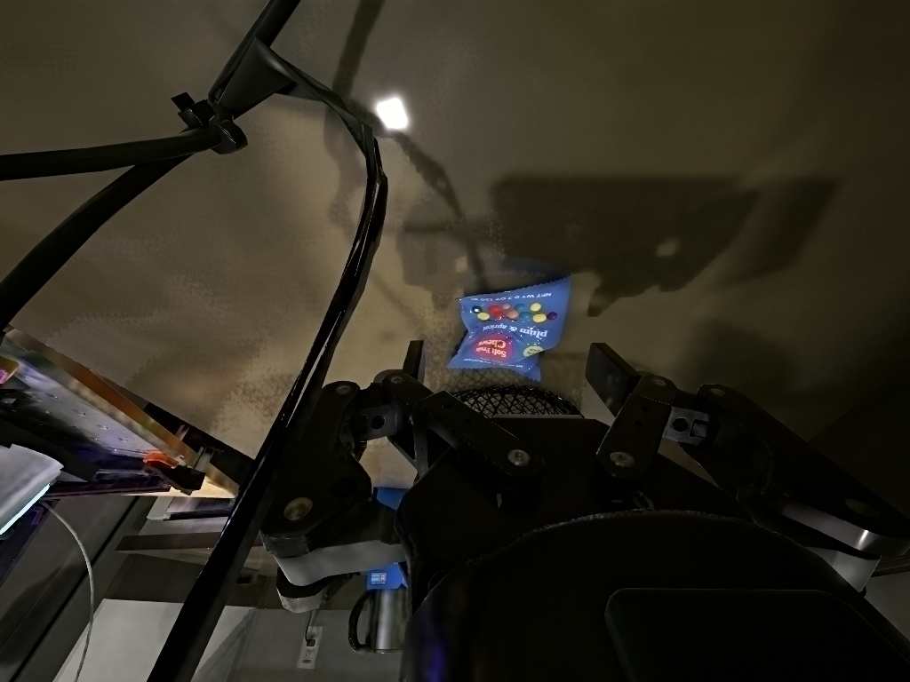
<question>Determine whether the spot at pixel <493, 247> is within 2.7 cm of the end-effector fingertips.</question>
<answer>No</answer>
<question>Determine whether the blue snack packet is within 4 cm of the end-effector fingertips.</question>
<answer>Yes</answer>
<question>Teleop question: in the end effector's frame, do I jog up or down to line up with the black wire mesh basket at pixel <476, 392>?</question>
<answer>Shift down.</answer>
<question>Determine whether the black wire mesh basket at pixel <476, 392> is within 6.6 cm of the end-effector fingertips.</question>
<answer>No</answer>
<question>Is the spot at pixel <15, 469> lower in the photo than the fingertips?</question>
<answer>Yes.</answer>
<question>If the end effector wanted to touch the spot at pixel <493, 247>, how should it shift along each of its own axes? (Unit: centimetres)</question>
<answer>You'd move 0.7 cm left, 5.4 cm up and 0.8 cm forward.</answer>
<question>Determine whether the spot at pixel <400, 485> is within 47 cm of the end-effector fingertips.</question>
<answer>Yes</answer>
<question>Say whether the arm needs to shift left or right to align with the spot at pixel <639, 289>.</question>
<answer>My answer: right.</answer>
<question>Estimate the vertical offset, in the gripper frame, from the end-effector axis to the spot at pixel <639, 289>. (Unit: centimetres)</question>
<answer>You need 2.9 cm up.</answer>
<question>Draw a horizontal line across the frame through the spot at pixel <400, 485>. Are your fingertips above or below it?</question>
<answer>The fingertips appear above the spot at pixel <400, 485> in the frame.</answer>
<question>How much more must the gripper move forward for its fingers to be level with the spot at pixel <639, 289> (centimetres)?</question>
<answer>1.6 cm forward.</answer>
